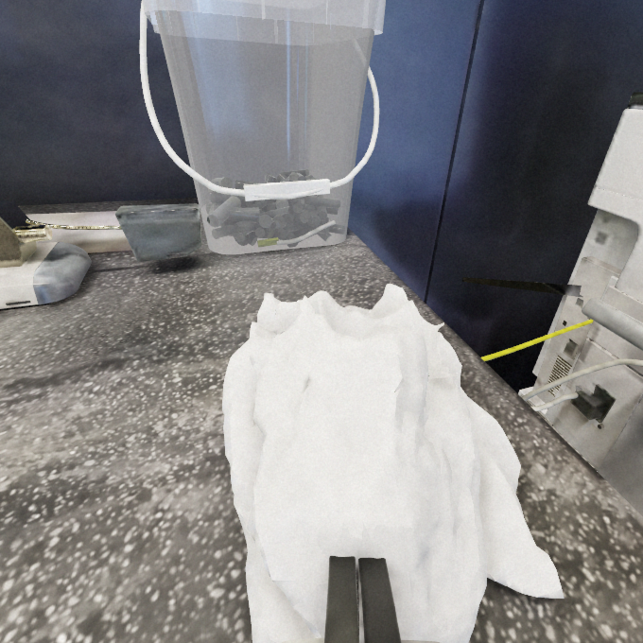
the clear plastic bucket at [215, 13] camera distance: 23 centimetres
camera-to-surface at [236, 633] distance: 13 centimetres
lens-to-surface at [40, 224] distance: 28 centimetres
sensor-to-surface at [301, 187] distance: 32 centimetres
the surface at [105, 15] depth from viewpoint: 39 centimetres
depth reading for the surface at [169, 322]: 27 centimetres
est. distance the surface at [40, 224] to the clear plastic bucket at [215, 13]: 20 centimetres
